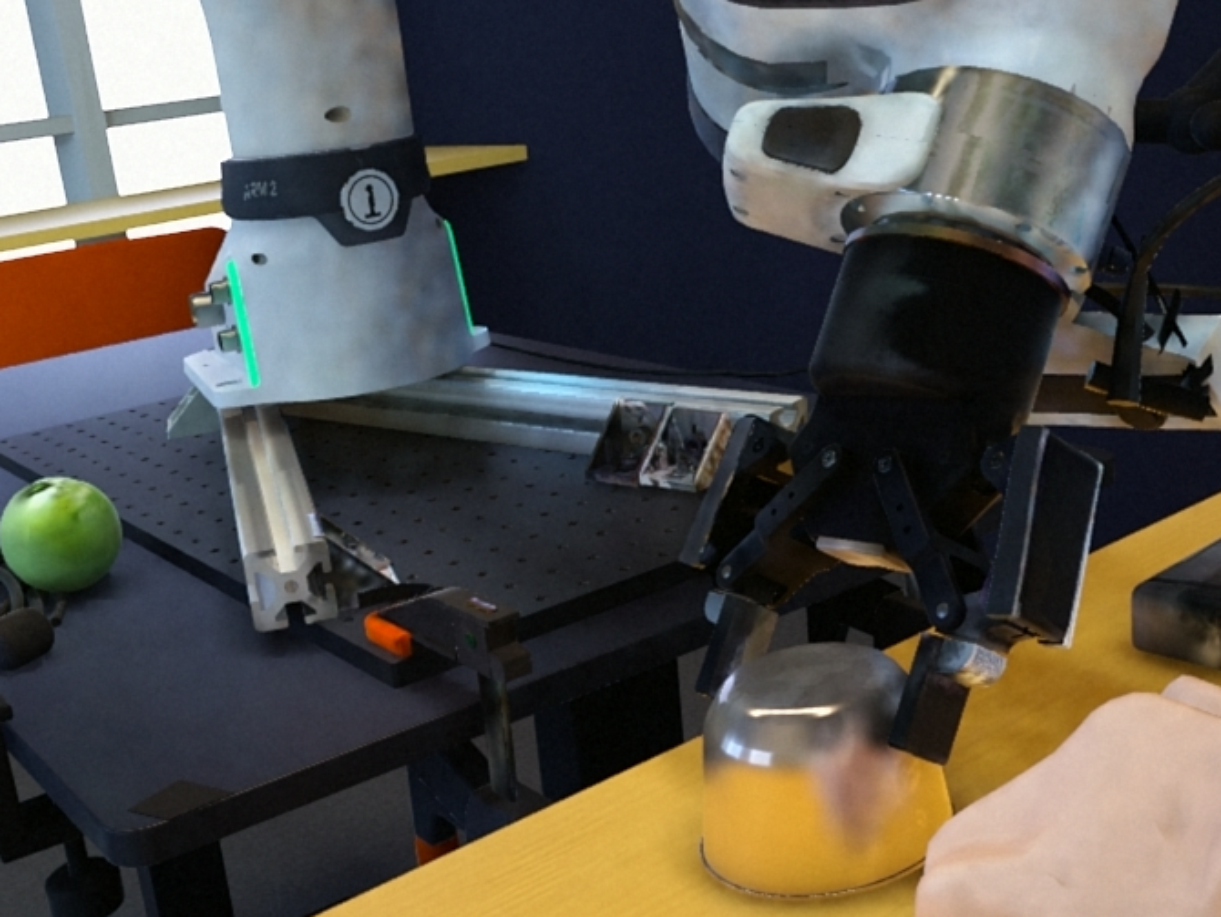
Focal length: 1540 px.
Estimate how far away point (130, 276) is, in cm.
222.4
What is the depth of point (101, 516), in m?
0.825
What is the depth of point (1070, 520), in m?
0.463
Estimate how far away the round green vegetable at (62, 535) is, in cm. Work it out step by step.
True span ≈ 6.2 cm
Edges: (0, 535), (121, 535)
Span in the image = 121 - 0 = 121 px
Depth = focal length * true span / span in the image = 1540 * 6.2 / 121 = 78.9 cm
